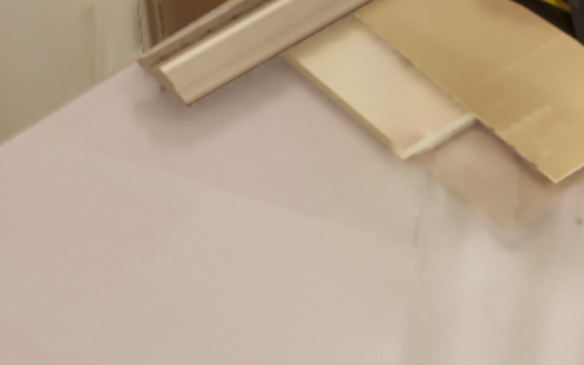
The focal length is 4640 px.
The scene depth at the cream board at x=408, y=115 is 2.5 metres.
The actual distance between point x=569, y=175 and the cream board at x=408, y=115 is close to 0.1 metres.
The depth of point x=375, y=181 is 2.5 metres.
